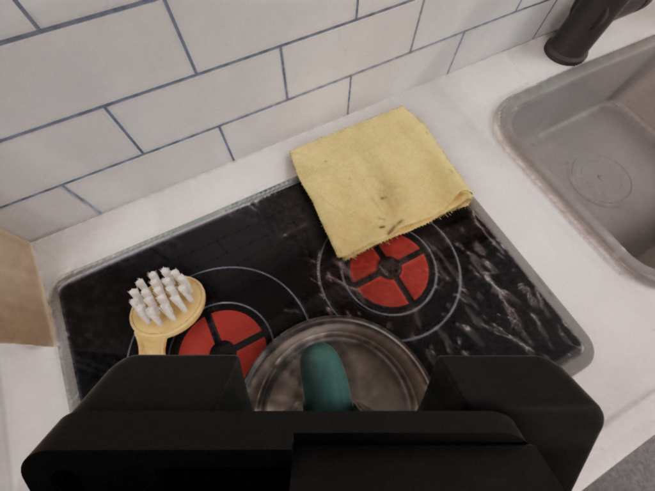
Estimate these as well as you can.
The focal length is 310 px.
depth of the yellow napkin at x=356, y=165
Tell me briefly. In this image, the depth of the yellow napkin at x=356, y=165 is roughly 8.6 inches.
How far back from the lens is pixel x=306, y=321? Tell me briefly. From where the picture was taken, pixel x=306, y=321 is about 6.1 inches away.
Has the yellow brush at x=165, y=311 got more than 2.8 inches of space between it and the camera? yes
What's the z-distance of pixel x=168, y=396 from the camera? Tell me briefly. In camera coordinates, pixel x=168, y=396 has a depth of 1.7 inches.
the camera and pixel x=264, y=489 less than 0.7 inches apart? no
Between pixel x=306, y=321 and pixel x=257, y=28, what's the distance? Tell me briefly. As the crow flies, pixel x=306, y=321 to pixel x=257, y=28 is 6.1 inches.
